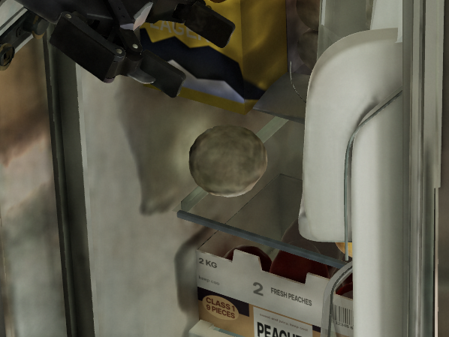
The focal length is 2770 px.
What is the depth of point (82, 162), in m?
2.832
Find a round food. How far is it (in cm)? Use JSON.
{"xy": [238, 166], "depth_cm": 292.8}
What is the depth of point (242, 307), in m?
3.049
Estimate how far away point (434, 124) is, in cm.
189.4
